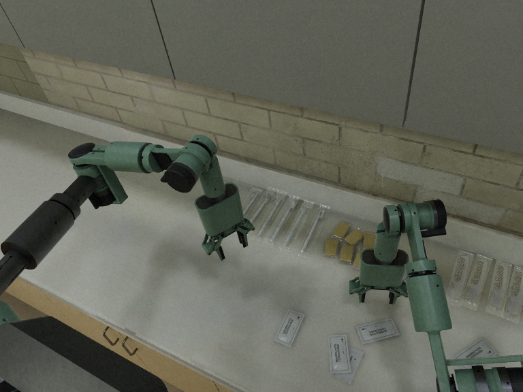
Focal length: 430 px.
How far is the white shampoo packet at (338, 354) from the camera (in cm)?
101.8
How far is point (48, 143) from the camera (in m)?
1.744
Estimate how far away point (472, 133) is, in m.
0.575
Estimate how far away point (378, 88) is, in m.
0.595
